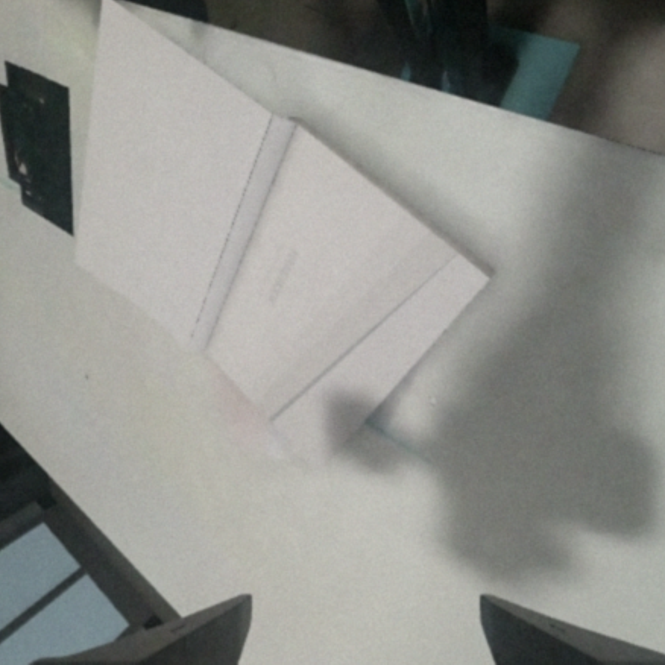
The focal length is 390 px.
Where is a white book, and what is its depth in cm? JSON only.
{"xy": [287, 324], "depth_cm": 28.5}
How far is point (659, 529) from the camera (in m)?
0.211
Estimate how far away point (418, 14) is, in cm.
58.6
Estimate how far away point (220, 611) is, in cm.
12.7
